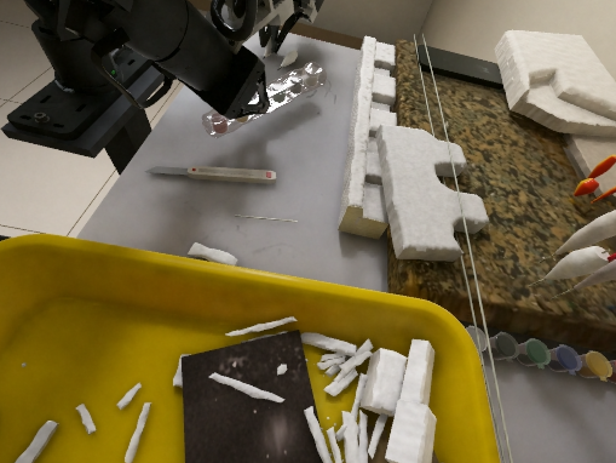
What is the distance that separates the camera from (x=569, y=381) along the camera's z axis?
0.274 metres

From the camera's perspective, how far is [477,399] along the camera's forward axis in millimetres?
208

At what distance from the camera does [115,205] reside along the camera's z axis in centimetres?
30.9

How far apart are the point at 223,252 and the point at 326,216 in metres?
0.126

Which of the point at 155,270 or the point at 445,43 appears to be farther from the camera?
the point at 445,43

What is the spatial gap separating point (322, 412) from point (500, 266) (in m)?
0.214

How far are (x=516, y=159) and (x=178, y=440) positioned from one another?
0.478 meters

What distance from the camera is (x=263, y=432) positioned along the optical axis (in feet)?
0.694

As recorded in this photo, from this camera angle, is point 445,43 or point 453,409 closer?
point 453,409

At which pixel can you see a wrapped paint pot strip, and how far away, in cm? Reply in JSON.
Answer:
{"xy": [216, 126], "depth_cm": 33.6}

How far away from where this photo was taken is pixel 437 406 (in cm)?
22.9

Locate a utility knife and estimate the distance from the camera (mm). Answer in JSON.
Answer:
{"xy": [199, 175], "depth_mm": 338}

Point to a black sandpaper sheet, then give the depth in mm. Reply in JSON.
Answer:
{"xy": [269, 439], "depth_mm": 210}

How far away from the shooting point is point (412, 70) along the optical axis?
469 mm

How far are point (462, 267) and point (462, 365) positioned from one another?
0.087 metres

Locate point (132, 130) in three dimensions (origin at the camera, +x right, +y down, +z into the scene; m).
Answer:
(-0.248, -0.143, 0.417)

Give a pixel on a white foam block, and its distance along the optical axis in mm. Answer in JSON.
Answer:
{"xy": [533, 63], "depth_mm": 445}

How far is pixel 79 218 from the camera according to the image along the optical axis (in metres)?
1.168

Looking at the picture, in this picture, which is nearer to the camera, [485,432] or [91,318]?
[485,432]

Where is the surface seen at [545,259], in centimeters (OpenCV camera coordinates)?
(23.8, 2.9, 28.0)

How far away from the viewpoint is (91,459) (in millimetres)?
195
